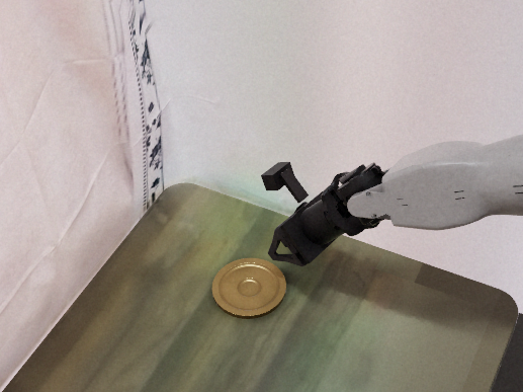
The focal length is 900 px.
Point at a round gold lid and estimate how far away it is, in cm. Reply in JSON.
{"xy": [238, 299], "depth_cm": 134.3}
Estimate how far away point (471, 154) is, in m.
1.10
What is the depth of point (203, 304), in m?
1.34
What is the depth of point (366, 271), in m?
1.40
